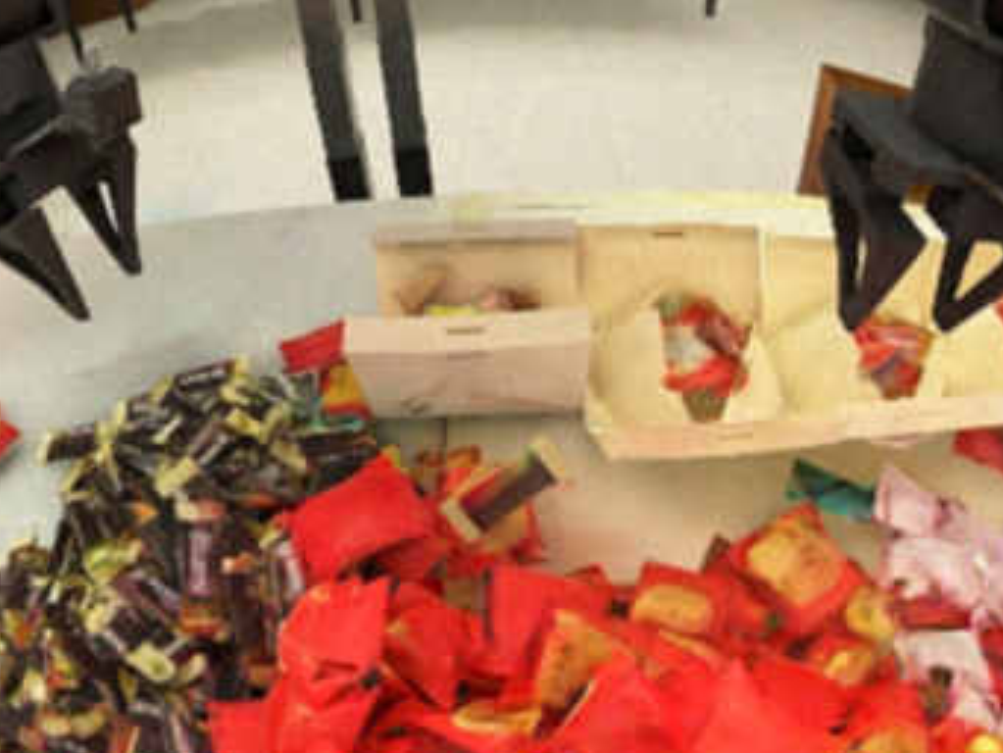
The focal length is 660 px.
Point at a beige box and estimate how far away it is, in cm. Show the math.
Position in the image: (419, 372)
Edges: (344, 322), (590, 313)
Size in pixels = √((590 - 344)² + (322 - 313)²) = 246 px
True size ≈ 12.6 cm
Depth = focal length · true size / size in pixels = 660 · 12.6 / 246 = 33.8 cm
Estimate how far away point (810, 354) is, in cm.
38.9
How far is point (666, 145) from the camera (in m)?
1.920
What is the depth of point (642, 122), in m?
2.008
